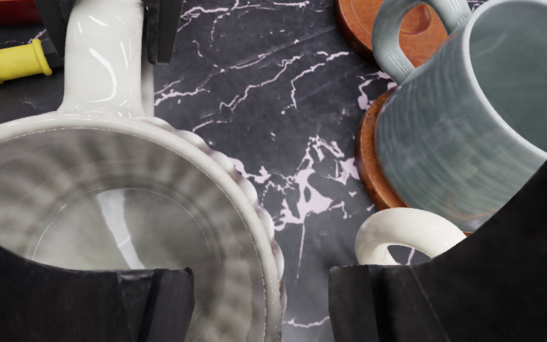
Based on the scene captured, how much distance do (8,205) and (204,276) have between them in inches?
2.80

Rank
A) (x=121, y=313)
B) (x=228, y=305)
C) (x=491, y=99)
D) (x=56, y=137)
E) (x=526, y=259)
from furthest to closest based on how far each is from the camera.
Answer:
(x=491, y=99)
(x=228, y=305)
(x=56, y=137)
(x=121, y=313)
(x=526, y=259)

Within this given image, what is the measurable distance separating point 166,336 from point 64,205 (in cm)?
8.0

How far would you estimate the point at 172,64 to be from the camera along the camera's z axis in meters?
0.26

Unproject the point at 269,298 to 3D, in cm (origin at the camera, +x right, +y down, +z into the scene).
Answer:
(-0.1, 2.9, 9.0)

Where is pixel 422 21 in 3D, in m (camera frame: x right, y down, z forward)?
(0.112, -0.113, 0.306)

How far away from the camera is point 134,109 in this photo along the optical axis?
9.7cm

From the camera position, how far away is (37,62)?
222 mm

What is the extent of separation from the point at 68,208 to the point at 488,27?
0.712 ft

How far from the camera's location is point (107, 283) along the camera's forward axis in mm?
66

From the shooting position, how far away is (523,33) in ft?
0.70

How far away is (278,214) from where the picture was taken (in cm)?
23.1

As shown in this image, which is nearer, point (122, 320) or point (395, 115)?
point (122, 320)

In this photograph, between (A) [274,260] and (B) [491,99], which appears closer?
(A) [274,260]

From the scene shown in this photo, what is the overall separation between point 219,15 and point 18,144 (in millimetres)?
202

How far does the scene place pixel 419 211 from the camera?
161 mm

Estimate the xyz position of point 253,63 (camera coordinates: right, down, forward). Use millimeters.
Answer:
(-13, -71, 268)

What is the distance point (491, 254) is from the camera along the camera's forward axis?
37 millimetres

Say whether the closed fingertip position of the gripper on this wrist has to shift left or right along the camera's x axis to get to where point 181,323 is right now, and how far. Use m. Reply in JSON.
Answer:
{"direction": "left", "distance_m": 0.020}

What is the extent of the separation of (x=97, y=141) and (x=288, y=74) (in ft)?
0.54

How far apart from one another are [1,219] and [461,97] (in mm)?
181

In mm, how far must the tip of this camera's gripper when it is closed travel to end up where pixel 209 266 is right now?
50

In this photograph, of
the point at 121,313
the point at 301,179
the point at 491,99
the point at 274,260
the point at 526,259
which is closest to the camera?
the point at 526,259

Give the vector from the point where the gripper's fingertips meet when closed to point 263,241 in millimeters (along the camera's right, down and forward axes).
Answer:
(2, -9, -22)

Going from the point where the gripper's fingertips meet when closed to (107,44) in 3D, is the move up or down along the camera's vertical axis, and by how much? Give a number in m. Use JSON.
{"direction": "up", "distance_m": 0.054}

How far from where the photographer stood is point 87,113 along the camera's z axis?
86 millimetres
